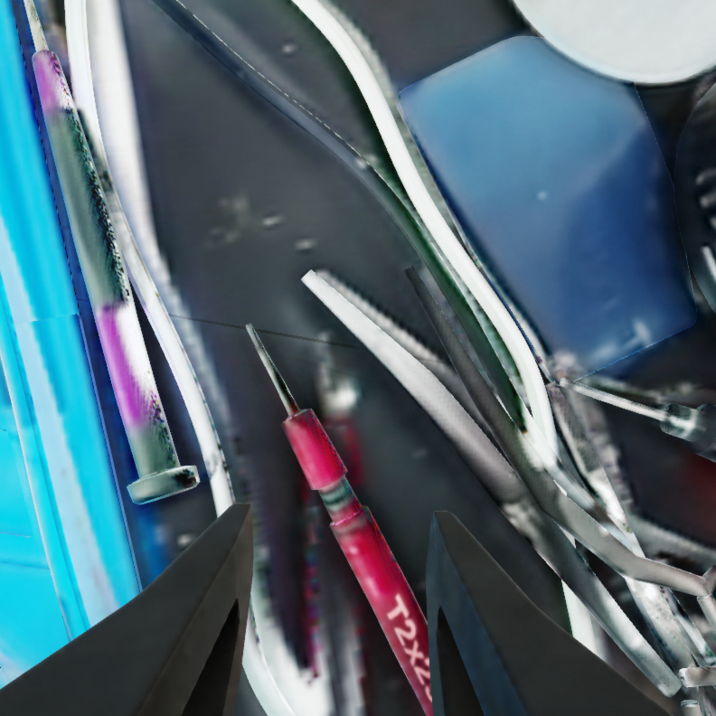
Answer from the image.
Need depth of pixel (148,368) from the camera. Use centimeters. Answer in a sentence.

Pixel (148,368) appears at a camera distance of 13.2 centimetres.

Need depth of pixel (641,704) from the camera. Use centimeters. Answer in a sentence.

Pixel (641,704) appears at a camera distance of 6.1 centimetres.

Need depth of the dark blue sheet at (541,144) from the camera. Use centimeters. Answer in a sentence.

The dark blue sheet at (541,144) appears at a camera distance of 17.1 centimetres.

